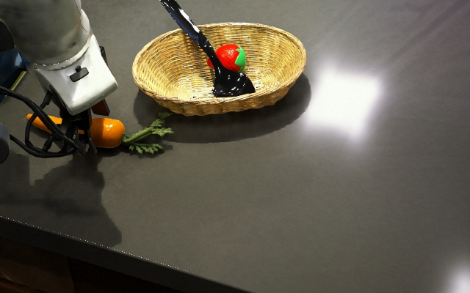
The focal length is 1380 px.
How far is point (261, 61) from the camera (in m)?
1.849
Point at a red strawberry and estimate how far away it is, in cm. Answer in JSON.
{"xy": [229, 60], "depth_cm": 181.0}
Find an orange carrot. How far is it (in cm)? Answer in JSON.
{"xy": [112, 138], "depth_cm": 174.0}
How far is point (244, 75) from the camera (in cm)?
181.4
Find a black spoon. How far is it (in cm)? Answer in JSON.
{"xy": [234, 82], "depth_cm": 181.3}
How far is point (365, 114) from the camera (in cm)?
177.5
